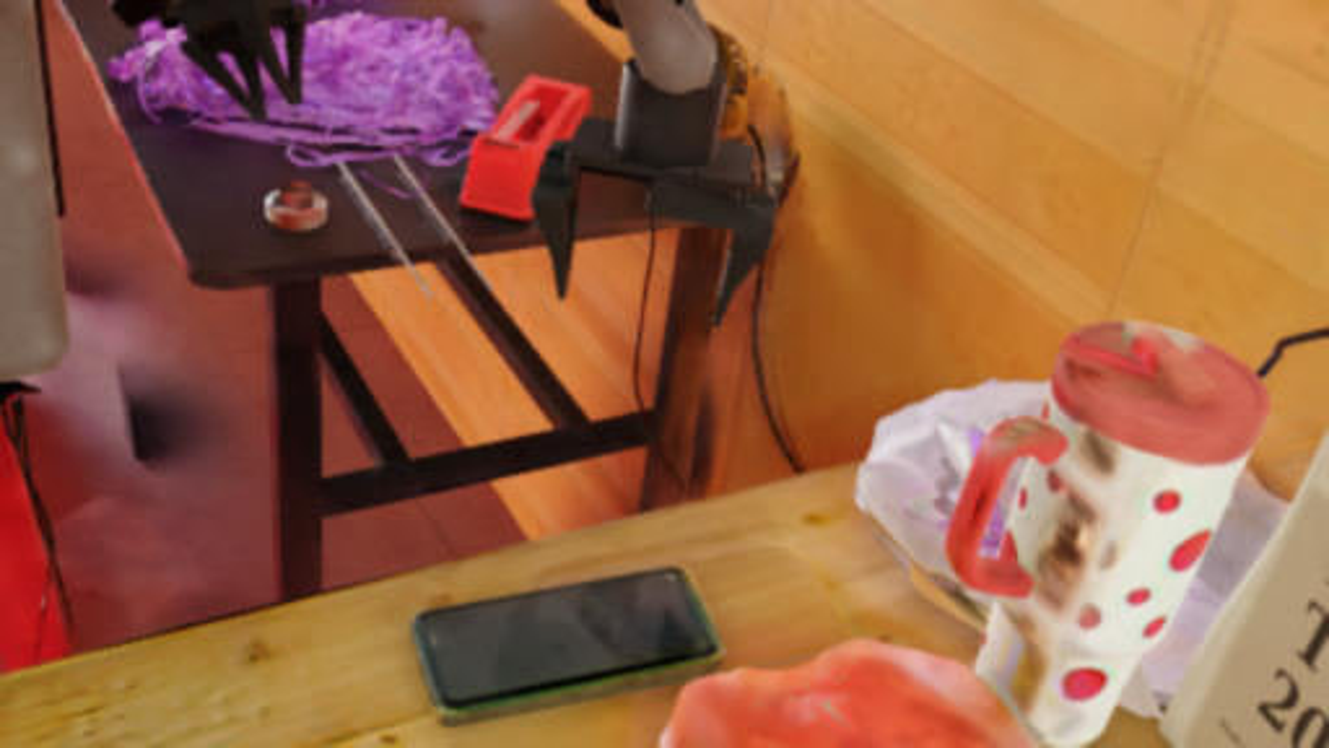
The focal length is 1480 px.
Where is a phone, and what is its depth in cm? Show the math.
Pixel: (484, 666)
Edges: (418, 672), (710, 616)
Size in pixels = sqrt((710 - 418)^2 + (672 - 616)^2) = 297 px
True size ≈ 17.0 cm
Depth = focal length * true size / size in pixels = 1480 * 17.0 / 297 = 84.7 cm
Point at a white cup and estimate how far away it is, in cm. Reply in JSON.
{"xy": [1081, 502], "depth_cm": 72.5}
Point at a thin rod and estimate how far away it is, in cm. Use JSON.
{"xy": [385, 232], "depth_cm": 116.0}
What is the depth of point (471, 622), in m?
0.83
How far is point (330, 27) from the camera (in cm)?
133.0
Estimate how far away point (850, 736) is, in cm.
74.3
